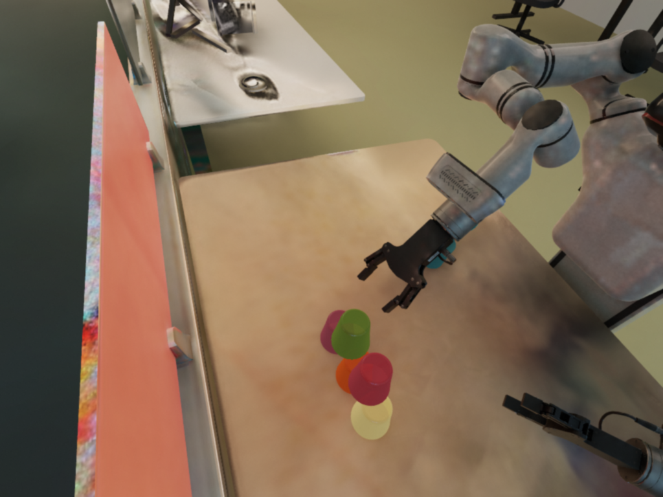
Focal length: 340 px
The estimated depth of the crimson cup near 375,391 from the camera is 55 cm.
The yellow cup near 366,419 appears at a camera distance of 58 cm.
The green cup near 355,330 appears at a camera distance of 59 cm.
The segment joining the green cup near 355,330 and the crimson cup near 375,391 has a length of 10 cm.
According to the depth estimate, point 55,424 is 60 cm from the camera.
